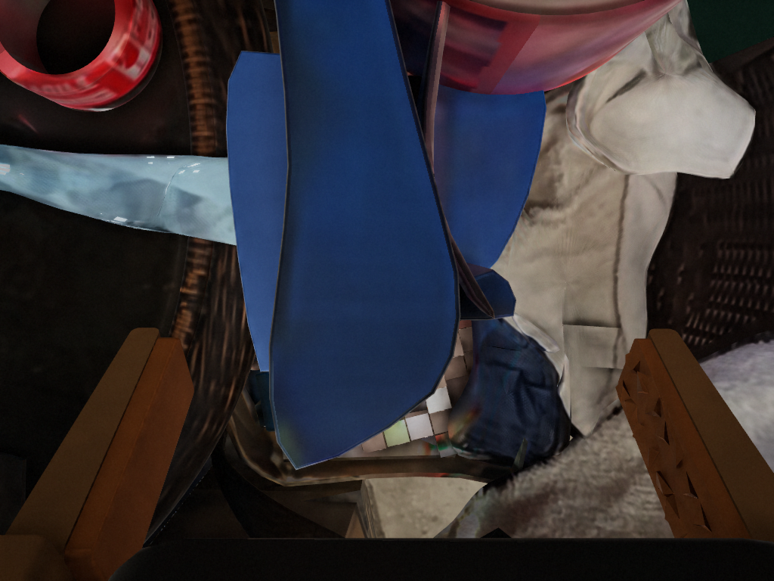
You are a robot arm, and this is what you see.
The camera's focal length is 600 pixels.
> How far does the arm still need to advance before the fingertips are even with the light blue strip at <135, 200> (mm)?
293 millimeters.
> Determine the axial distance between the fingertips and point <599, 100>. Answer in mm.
393 millimeters.
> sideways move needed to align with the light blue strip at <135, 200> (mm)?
174 millimeters to the left.
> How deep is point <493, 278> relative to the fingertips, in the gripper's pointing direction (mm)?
20 millimeters.
